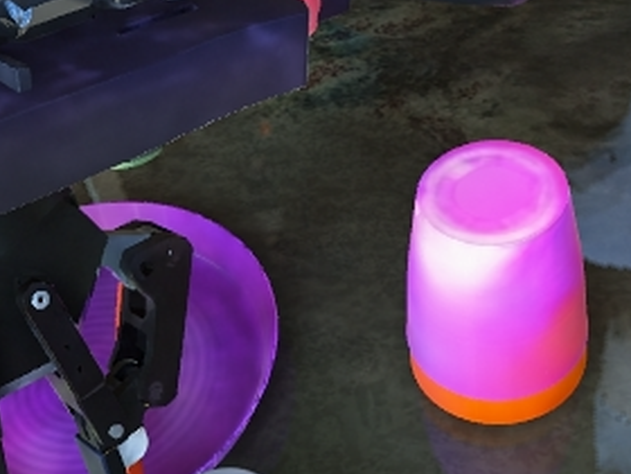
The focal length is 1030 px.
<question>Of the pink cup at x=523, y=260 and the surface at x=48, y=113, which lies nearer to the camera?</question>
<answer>the surface at x=48, y=113</answer>
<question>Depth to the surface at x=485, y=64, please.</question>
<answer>587 millimetres</answer>
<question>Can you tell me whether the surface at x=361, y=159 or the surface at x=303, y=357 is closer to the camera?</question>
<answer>the surface at x=303, y=357</answer>
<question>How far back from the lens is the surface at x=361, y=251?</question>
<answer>505 millimetres</answer>
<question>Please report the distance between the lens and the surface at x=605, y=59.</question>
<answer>573 millimetres</answer>
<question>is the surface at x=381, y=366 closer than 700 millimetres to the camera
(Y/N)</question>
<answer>Y</answer>
